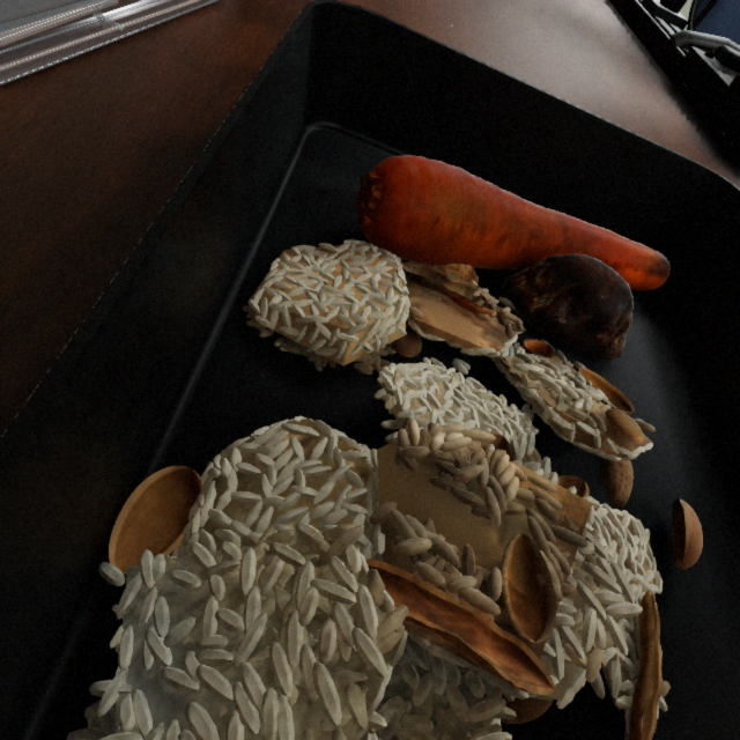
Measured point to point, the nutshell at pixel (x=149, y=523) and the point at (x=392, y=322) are 7 centimeters apart.
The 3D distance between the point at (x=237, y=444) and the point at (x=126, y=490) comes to 2 centimeters.
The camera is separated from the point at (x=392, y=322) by 14 centimeters.
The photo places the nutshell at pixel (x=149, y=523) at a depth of 10 centimeters.
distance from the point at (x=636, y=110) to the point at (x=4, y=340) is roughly 44 centimeters
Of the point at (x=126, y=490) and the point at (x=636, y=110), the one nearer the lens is the point at (x=126, y=490).
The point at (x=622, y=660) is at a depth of 10 centimeters.
